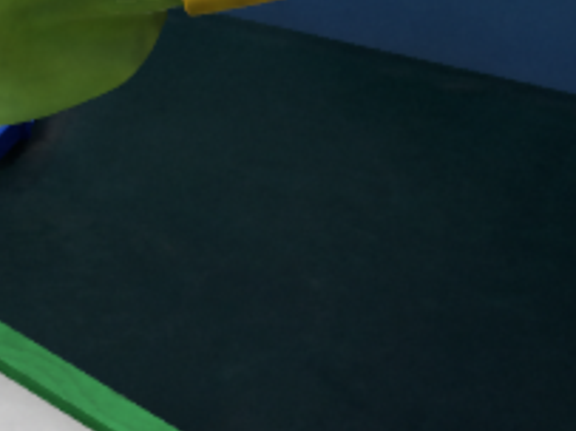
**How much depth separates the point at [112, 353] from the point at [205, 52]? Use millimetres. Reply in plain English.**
The front-to-back separation from the point at [112, 353] back to the point at [205, 52] is 193 mm.

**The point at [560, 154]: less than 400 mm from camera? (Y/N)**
N

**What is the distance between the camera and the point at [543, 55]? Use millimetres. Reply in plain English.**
The distance from the camera to the point at [543, 55] is 880 mm.

